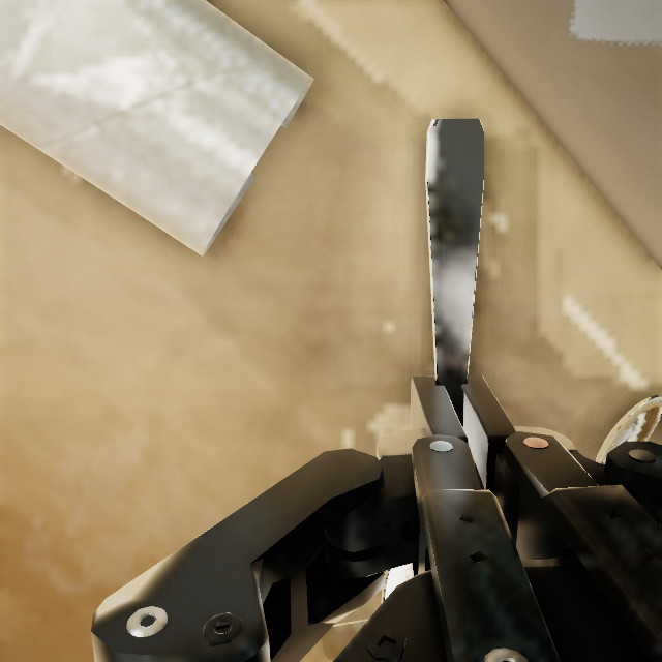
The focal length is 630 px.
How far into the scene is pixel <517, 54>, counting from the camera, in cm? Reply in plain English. In this image, the depth of pixel <517, 54> is roughly 13.8 centimeters.
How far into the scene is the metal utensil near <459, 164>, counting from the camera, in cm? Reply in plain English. In this image, the depth of the metal utensil near <459, 164> is roughly 14.9 centimeters.
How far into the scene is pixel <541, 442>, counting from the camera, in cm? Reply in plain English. In this image, the depth of pixel <541, 442> is roughly 12.4 centimeters.
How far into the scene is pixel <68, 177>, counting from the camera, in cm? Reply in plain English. In this image, the depth of pixel <68, 177> is roughly 16.4 centimeters.
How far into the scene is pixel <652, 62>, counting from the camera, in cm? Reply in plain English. In this image, the depth of pixel <652, 62> is roughly 9.4 centimeters.
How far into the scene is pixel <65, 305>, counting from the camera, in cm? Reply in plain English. In this image, the depth of pixel <65, 305> is roughly 17.4 centimeters.
